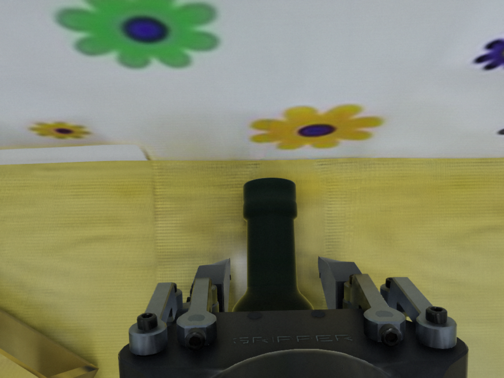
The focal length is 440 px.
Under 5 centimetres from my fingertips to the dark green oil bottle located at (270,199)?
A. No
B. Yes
B
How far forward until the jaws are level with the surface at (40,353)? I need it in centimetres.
1.7 centimetres
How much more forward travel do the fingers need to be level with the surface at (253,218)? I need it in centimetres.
1.8 centimetres
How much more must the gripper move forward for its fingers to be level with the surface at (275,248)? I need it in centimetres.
0.7 centimetres
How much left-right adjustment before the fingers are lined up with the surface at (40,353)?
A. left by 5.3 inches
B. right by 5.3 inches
A
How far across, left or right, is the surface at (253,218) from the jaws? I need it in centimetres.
left by 1.0 centimetres
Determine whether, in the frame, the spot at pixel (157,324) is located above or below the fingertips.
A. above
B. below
B
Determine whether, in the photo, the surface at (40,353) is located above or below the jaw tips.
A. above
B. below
B
